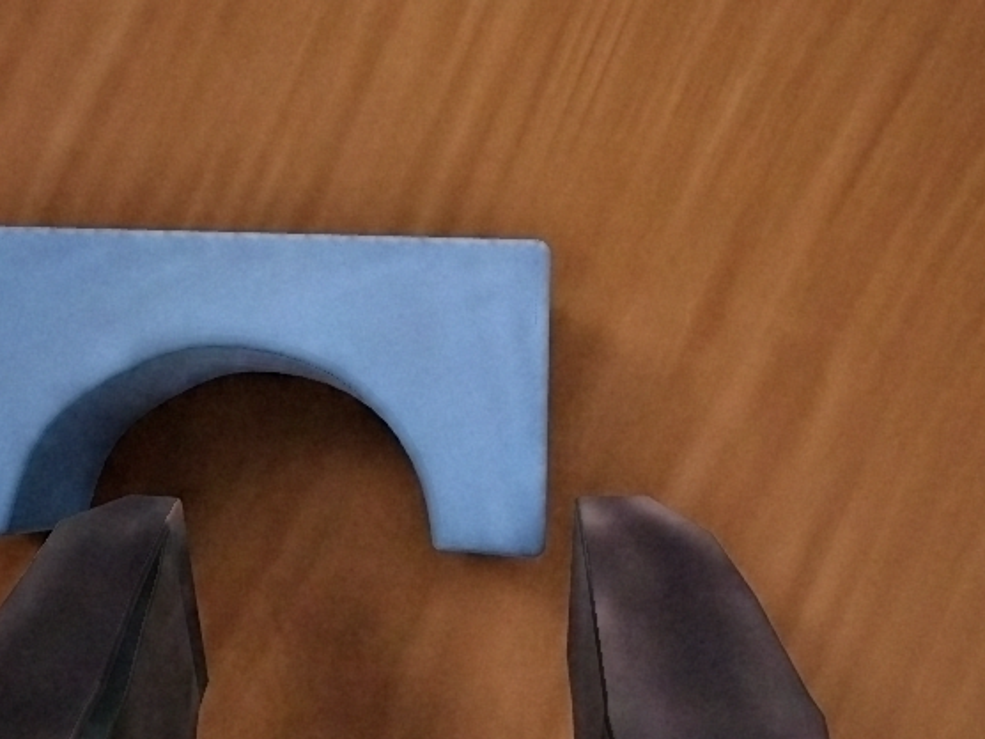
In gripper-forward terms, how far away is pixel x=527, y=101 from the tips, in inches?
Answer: 2 inches.
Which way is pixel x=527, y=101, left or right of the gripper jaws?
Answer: Right.
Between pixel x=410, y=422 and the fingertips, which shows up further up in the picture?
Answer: Pixel x=410, y=422.
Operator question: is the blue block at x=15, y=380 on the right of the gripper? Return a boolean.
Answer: False
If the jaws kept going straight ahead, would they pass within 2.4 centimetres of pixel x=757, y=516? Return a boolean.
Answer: False
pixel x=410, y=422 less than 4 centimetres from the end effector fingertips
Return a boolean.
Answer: True
